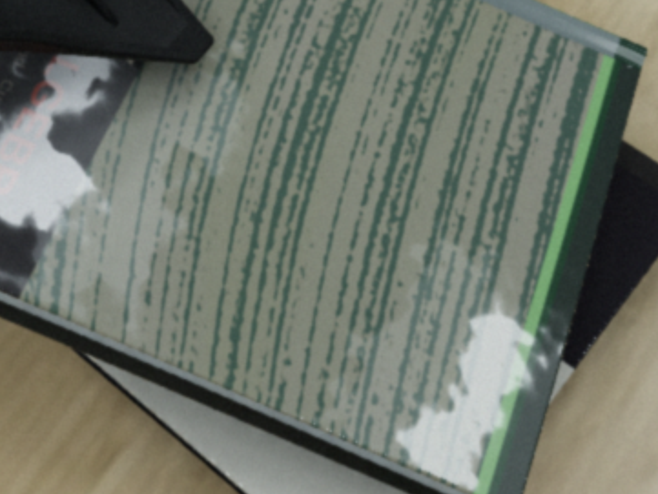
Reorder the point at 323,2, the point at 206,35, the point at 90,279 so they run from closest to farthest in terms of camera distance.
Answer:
the point at 90,279
the point at 206,35
the point at 323,2

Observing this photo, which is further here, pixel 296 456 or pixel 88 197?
pixel 296 456

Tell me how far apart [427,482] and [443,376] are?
4.2 cm

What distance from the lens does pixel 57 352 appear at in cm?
39.2

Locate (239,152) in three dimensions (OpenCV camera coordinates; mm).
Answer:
(-31, -33, 342)

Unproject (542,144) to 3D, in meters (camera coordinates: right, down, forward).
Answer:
(0.079, -0.038, 0.371)

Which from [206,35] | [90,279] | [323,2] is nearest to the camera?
[90,279]

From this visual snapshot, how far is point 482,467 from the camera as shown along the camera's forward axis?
323mm

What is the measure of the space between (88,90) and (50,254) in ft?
0.205

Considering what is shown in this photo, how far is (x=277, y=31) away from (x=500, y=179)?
0.098 m

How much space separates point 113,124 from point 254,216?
0.192 feet

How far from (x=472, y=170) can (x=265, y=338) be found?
10.1 centimetres

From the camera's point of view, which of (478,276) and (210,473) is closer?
(478,276)

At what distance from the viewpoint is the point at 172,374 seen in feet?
1.114

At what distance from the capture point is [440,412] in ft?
1.071

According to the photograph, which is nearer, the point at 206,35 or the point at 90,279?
the point at 90,279

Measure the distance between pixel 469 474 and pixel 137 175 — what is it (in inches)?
5.82

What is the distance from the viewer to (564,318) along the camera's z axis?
1.144ft

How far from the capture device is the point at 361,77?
364 mm

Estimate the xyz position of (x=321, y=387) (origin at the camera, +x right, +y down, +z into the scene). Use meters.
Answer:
(-0.002, 0.046, 0.320)

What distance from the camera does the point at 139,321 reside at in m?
0.314

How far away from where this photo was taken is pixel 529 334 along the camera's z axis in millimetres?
343

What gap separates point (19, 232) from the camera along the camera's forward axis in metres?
0.314
